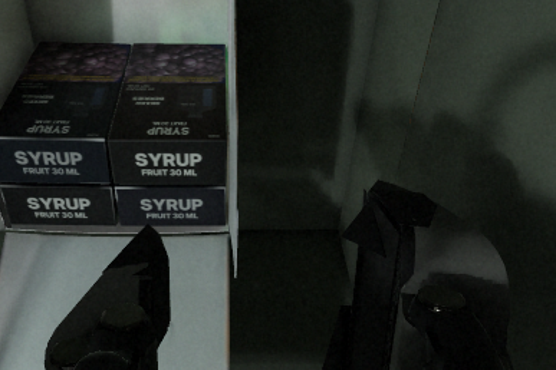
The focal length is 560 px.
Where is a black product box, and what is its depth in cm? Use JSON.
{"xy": [183, 142], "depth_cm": 24.3}
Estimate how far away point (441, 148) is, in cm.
21.3
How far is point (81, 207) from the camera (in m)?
0.266
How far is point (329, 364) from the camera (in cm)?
15.0
